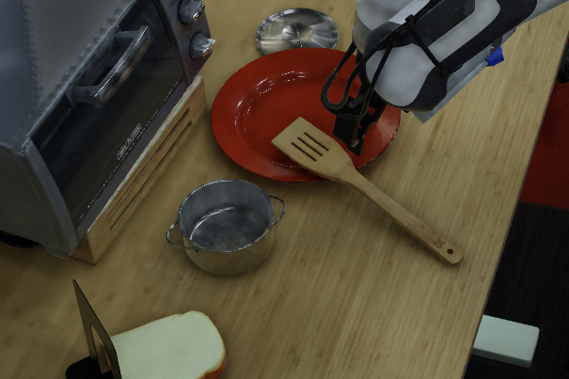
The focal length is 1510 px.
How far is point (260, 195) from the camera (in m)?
1.915
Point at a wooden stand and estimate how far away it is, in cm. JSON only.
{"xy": [177, 118], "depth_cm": 200.4}
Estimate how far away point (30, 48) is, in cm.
183.1
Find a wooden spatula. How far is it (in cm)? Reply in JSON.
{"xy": [325, 153], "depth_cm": 197.2}
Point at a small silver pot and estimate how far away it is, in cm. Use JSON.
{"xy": [241, 220], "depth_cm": 194.6}
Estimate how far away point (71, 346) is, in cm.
182.5
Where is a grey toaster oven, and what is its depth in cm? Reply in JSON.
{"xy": [109, 6], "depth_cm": 187.5}
